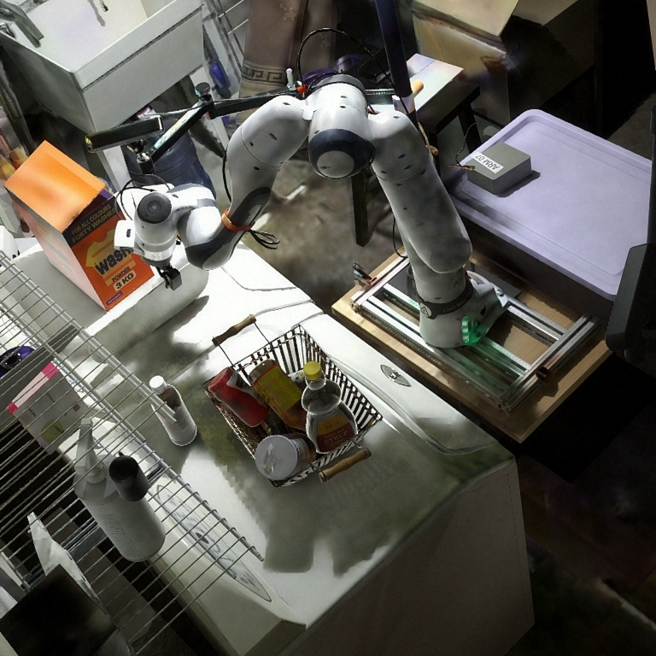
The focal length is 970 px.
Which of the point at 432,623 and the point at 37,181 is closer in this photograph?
the point at 432,623

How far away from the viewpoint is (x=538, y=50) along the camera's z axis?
10.526 feet

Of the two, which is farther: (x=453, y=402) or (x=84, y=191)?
(x=453, y=402)

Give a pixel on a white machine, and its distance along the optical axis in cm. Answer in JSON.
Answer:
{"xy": [451, 430], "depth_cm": 202.9}

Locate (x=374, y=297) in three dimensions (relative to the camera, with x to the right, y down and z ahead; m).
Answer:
(0.115, -0.075, 2.396)

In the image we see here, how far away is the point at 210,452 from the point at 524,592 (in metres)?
0.910

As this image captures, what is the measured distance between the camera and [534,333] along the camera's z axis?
225.1 cm

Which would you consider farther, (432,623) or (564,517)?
(564,517)

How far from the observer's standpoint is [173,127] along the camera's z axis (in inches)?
88.18

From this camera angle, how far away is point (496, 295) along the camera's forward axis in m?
2.273

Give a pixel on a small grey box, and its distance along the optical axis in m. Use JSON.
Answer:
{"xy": [500, 166], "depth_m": 2.352}

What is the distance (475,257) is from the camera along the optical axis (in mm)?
2461

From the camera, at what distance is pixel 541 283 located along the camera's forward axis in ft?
7.582

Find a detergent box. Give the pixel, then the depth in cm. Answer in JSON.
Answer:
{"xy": [83, 248], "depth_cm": 225.4}

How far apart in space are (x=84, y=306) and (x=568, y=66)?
1.916 m

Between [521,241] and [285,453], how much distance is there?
0.791 metres

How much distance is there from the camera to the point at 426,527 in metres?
1.873

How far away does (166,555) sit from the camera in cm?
174.7

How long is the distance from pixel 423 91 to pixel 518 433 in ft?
4.591

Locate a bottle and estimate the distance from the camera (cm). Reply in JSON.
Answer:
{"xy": [323, 411], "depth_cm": 188.7}

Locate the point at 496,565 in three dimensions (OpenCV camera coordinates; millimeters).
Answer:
(383, 541, 2212)
